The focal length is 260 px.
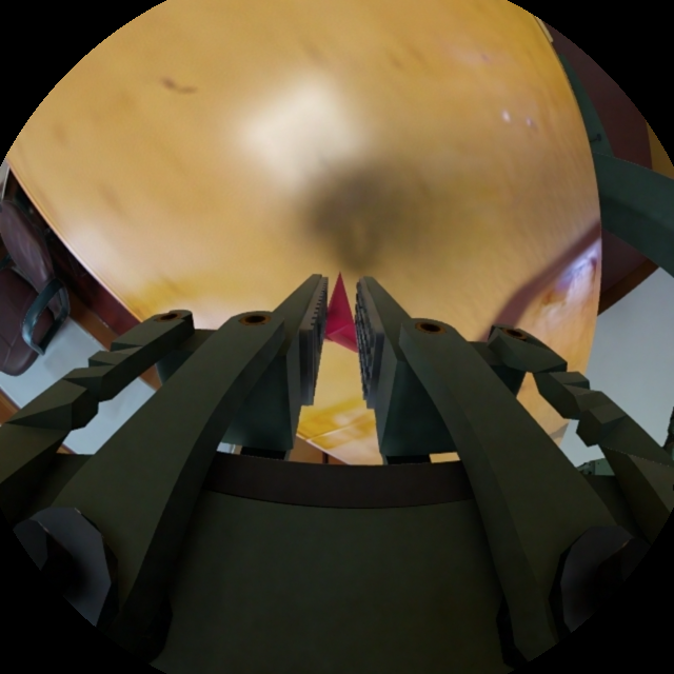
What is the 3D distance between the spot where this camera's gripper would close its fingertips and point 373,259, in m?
0.102

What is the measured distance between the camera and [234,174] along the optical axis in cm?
15.5

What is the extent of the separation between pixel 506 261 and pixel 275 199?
212 millimetres

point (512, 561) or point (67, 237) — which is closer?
point (512, 561)

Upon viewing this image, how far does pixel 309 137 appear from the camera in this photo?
142 millimetres

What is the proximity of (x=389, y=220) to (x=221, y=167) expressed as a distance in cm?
13.4

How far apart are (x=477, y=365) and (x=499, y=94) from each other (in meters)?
0.230

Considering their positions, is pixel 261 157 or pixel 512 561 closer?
pixel 512 561

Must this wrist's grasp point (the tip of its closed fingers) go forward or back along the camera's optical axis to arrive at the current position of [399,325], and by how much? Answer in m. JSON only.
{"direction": "back", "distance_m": 0.061}

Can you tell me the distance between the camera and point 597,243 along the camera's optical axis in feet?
0.590

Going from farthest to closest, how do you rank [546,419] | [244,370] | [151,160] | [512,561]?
[546,419] → [151,160] → [244,370] → [512,561]

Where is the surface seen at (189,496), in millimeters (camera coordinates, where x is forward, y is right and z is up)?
(16, -12, -13)

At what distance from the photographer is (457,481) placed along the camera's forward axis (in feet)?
0.069

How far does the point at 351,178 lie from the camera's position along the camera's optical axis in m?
0.163

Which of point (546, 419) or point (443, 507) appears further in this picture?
point (546, 419)

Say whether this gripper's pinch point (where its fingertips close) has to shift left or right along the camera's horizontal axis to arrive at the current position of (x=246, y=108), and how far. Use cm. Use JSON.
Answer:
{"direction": "left", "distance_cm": 6.5}

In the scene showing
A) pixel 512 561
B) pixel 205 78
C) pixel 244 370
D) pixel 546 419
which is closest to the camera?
pixel 512 561

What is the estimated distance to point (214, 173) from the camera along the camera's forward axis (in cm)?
15.2

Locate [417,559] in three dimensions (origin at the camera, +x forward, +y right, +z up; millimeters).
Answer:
(14, 6, -17)

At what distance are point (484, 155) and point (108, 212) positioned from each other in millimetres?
326

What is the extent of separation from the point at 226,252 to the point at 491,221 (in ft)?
0.742

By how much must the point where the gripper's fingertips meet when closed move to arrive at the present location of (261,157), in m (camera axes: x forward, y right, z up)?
(0.029, -0.056, 0.111)

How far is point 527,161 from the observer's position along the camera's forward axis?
142 mm

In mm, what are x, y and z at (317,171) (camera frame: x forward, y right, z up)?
(159, -14, 118)

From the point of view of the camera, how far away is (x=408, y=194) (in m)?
0.171

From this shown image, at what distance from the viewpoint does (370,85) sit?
117 millimetres

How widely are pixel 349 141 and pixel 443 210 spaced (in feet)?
0.295
